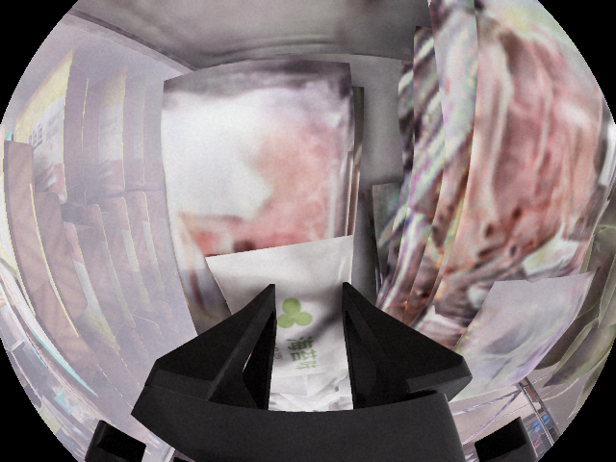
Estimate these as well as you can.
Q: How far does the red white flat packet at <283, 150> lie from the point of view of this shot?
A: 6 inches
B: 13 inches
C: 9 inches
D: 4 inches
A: D
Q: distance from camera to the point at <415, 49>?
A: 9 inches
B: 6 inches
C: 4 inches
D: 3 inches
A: D
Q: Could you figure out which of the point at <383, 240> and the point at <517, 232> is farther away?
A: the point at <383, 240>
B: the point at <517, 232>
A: A
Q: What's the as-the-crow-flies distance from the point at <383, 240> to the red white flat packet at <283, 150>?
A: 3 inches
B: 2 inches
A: A
